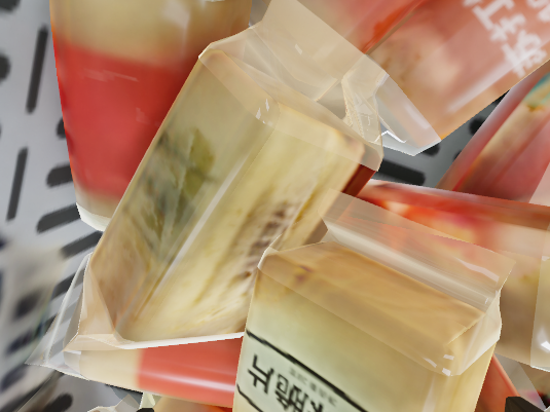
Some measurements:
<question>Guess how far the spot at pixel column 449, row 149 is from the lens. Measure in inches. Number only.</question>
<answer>6.1</answer>
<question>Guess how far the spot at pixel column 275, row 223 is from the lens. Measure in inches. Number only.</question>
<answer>4.1</answer>
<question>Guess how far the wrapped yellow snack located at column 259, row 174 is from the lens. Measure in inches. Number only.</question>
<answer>3.6</answer>
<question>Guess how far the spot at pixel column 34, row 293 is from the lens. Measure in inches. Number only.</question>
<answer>5.5</answer>
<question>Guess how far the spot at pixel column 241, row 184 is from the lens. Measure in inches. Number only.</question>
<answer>3.5</answer>
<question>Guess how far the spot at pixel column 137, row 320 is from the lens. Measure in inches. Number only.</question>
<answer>4.0</answer>
